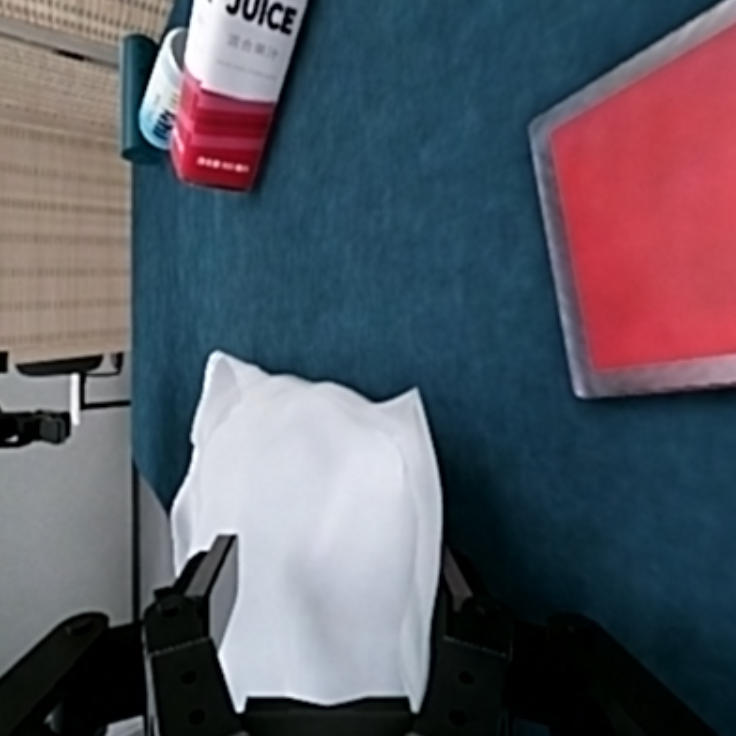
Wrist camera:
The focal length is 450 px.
fingertips to the juice bottle at [226, 126] along approach axis (cm): 15.9
tool-frame planar TCP move to the juice bottle at [226, 126] (cm; count right and down as positive): -7.1, -21.5
